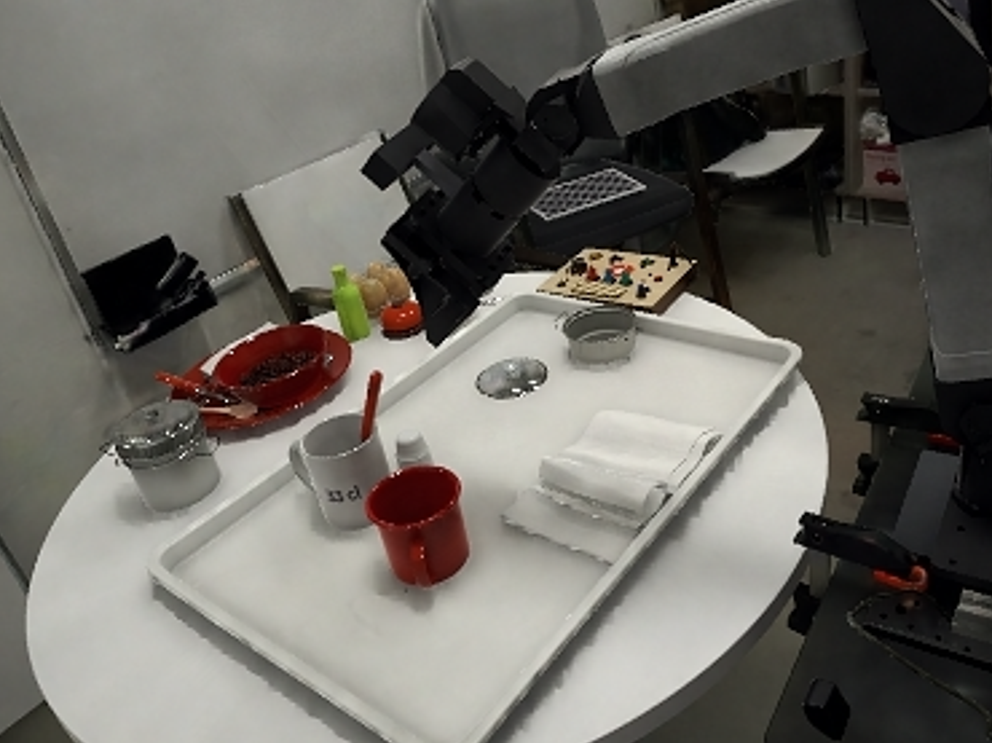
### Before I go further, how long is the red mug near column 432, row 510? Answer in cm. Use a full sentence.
A ruler laid along the red mug near column 432, row 510 would read about 12cm.

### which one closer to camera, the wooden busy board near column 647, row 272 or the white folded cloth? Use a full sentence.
Depth-wise, of the wooden busy board near column 647, row 272 and the white folded cloth, the nearer is the white folded cloth.

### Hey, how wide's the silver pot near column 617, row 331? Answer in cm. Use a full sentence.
Side to side, the width of the silver pot near column 617, row 331 is about 10cm.

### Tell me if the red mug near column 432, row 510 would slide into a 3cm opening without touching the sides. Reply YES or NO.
NO

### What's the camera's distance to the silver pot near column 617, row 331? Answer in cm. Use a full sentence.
The silver pot near column 617, row 331 appears at a camera distance of 118cm.

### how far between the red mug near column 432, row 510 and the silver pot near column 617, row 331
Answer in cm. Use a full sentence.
The vector from the red mug near column 432, row 510 to the silver pot near column 617, row 331 has a length of 42cm.

